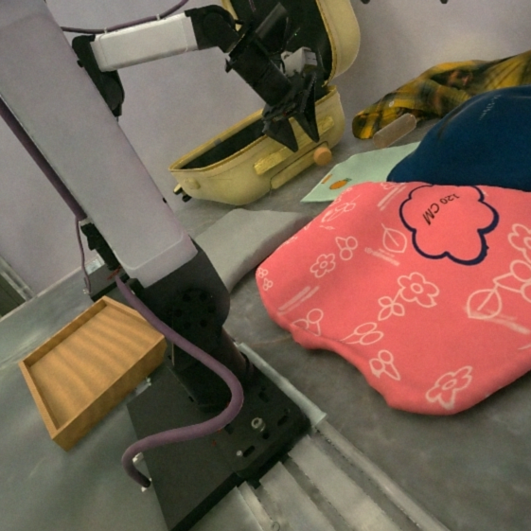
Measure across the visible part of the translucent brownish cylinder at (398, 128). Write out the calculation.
Real size: about 11.3 cm
Edge pixels: (374, 144), (421, 113)
Size in pixels = sqrt((421 - 374)^2 + (144 - 113)^2) = 56 px
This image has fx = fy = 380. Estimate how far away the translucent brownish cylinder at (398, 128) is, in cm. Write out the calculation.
Distance = focal length * real size / size in pixels = 380 * 11.3 / 56 = 76.7 cm
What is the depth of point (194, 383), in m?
0.340
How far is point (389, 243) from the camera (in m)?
0.441
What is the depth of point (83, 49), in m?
0.639
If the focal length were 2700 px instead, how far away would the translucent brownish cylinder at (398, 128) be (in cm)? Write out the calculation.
Distance = focal length * real size / size in pixels = 2700 * 11.3 / 56 = 544.8 cm
